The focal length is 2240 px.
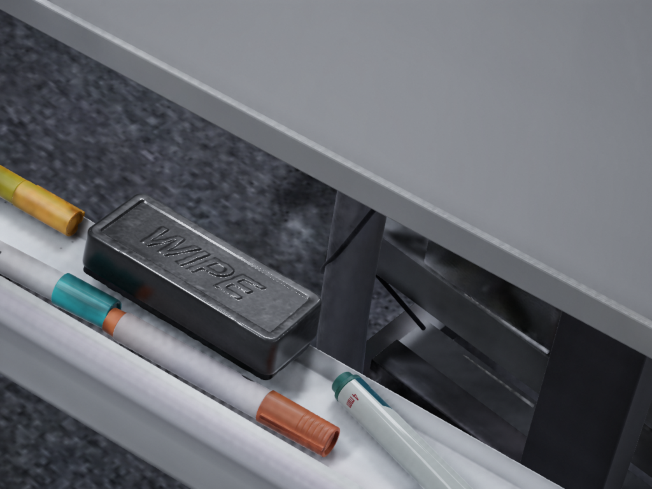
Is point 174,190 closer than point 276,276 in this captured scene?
No

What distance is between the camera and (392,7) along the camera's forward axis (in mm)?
908

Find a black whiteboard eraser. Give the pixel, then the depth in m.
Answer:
(269, 325), 1.165 m

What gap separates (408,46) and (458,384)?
1.20 meters

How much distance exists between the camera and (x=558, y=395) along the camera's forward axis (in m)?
1.75

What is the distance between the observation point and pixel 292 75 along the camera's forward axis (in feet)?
3.17

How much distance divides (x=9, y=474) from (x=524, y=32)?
1.31 meters

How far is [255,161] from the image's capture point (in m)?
2.42

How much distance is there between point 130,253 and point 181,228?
37 mm

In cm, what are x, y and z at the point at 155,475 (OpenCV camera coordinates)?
(-16.0, 21.7, 211.0)

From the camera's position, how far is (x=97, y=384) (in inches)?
45.80

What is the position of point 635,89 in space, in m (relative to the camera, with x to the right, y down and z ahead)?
(0.118, -0.059, 0.860)

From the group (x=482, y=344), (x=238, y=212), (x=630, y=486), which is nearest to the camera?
(x=482, y=344)

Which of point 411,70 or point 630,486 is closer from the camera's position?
point 411,70

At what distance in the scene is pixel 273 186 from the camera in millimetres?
2392

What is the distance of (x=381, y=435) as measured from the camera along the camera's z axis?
3.798 ft

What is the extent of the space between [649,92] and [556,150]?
60 millimetres

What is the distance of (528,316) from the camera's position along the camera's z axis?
1817mm

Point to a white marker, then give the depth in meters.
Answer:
(30, 275), 1.207 meters
